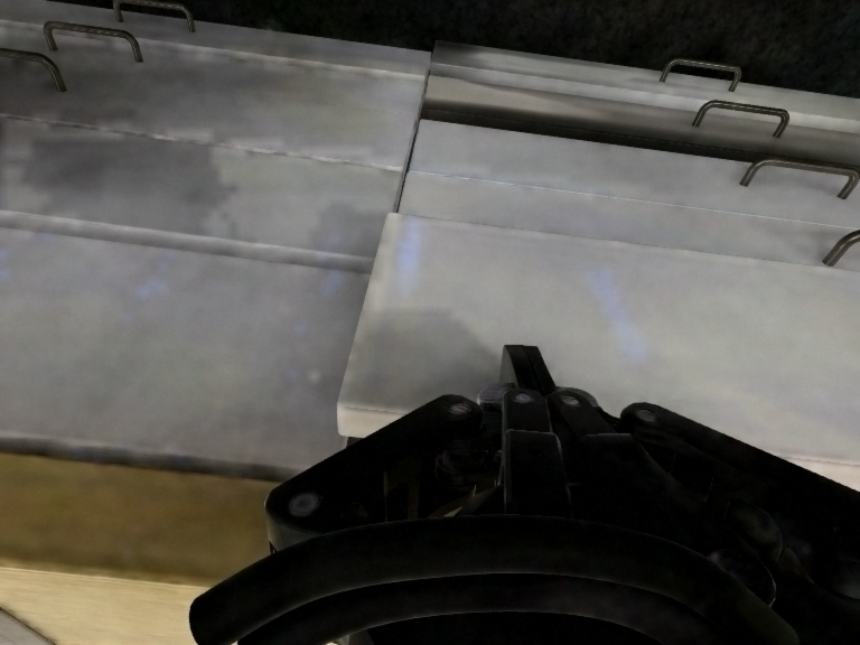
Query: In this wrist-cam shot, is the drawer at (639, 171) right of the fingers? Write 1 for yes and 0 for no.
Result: 1
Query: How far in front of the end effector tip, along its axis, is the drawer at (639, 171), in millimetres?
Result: 334 millimetres
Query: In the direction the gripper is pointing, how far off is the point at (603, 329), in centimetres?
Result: 4.1 centimetres
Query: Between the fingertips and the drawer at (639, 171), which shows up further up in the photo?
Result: the drawer at (639, 171)
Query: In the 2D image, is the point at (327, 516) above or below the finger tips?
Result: below
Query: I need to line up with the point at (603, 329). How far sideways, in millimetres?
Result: right: 45 millimetres
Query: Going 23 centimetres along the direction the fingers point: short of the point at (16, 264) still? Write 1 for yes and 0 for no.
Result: 0
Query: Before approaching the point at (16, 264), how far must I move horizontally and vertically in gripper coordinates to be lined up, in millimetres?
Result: left: 272 millimetres and up: 12 millimetres
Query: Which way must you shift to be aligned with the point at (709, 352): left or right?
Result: right
